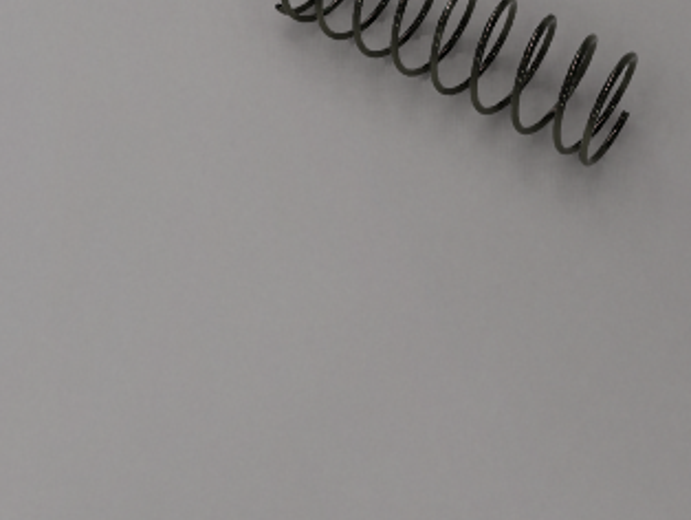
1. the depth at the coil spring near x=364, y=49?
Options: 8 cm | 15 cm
15 cm
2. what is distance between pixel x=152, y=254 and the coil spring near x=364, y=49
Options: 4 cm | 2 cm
4 cm
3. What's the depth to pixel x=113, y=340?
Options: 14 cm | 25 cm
14 cm
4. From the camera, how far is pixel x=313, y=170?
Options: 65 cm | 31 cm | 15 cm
15 cm
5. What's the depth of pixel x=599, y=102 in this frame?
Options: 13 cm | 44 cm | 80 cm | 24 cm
13 cm
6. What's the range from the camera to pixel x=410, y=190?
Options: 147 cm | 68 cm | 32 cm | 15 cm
15 cm
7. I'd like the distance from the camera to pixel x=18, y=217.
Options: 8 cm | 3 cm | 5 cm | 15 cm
15 cm
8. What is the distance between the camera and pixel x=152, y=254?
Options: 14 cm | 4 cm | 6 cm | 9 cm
14 cm
